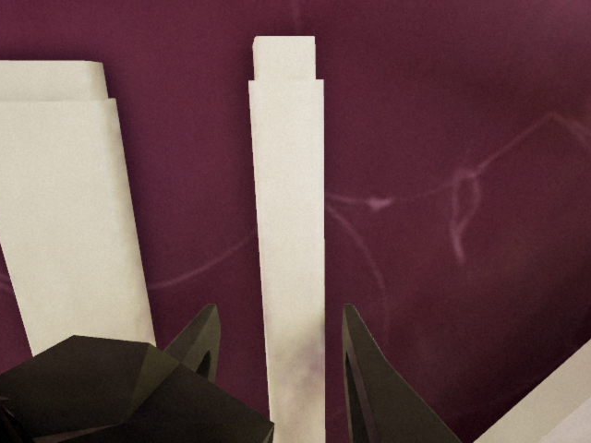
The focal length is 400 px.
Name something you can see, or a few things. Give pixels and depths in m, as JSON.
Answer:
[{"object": "white plastic leg", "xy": [295, 397], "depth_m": 0.143}]

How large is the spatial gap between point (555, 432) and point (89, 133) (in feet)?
0.648

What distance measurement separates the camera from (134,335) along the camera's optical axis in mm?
147

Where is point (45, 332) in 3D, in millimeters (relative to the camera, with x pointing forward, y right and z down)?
(142, -87, 39)

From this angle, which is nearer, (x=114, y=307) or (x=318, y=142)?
(x=318, y=142)

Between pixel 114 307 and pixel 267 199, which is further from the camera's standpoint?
pixel 114 307

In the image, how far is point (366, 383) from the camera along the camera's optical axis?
0.303ft

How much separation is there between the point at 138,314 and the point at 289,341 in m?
0.057

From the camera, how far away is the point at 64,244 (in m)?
0.132

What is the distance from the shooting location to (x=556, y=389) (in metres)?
0.157

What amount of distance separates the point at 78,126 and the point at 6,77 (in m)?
0.022

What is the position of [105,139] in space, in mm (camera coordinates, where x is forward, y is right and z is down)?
(125, -58, -25)

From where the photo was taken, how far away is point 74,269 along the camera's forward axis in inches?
5.34

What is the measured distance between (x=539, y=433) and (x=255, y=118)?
0.161 metres

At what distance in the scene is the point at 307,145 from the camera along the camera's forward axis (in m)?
0.114

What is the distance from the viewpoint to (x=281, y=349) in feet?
0.444

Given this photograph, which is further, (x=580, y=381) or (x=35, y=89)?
(x=580, y=381)

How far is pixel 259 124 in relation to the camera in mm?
110
